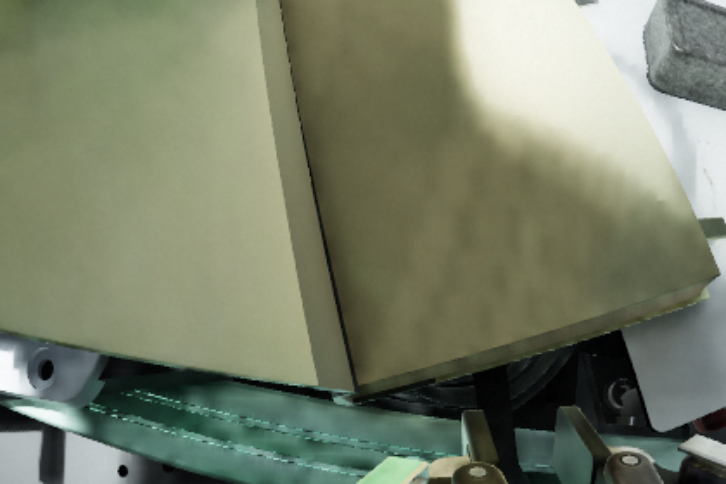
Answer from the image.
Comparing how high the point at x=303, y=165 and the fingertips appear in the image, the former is higher.
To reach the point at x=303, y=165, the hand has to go left.
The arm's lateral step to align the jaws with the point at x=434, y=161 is 2.7 cm left.
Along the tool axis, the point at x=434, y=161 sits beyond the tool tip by 3.8 cm.
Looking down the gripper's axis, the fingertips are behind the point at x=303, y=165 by 3.7 cm.
